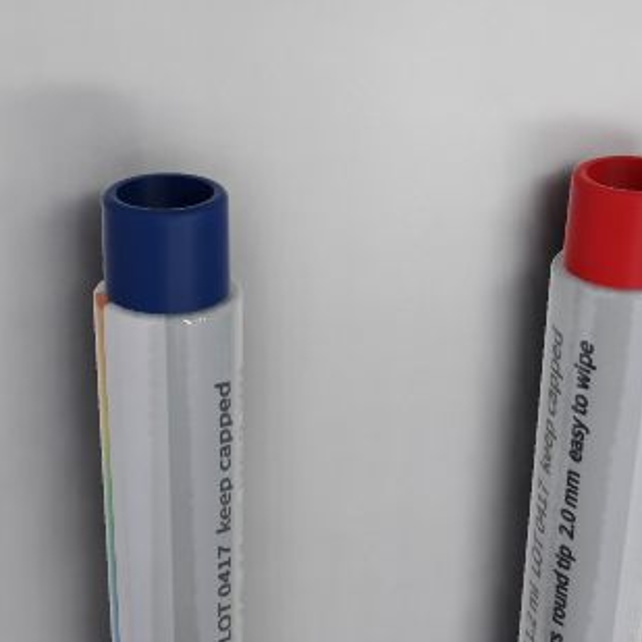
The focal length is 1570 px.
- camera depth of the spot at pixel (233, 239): 12.6 cm
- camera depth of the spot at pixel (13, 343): 12.8 cm
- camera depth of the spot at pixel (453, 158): 12.5 cm
